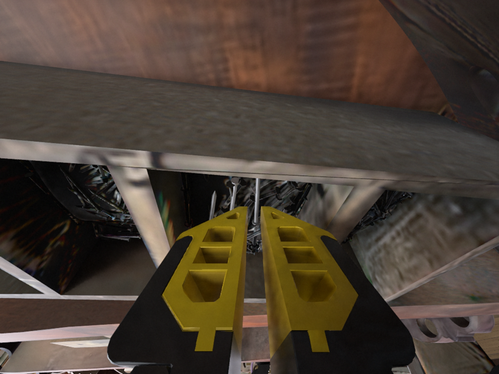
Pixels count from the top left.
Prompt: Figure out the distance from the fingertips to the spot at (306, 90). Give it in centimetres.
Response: 9.9

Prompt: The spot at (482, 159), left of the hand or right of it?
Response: right

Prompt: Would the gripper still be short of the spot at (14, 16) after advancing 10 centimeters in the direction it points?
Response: no

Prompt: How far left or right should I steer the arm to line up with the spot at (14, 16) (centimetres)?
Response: left: 13.7

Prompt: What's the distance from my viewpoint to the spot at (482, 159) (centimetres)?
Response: 8.5

